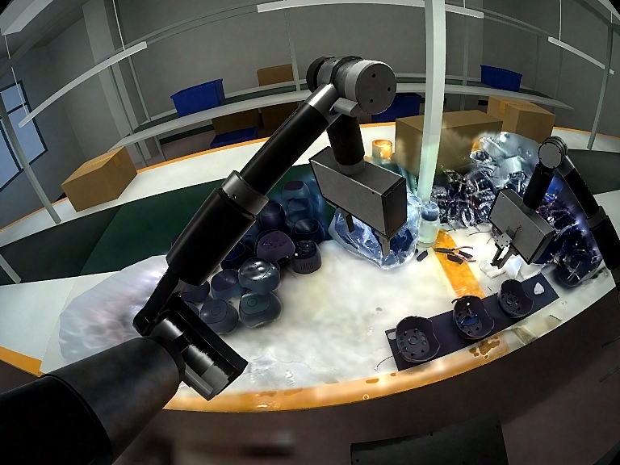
Straight-line distance, the tall square post at x=437, y=7 to the dark purple rounded housing at x=272, y=241: 68.9 cm.
From the look of it, the tall square post at x=437, y=7 is 35.5 cm from the camera.
In this image, the depth of the spot at pixel x=58, y=292 is roughly 70.9 cm.
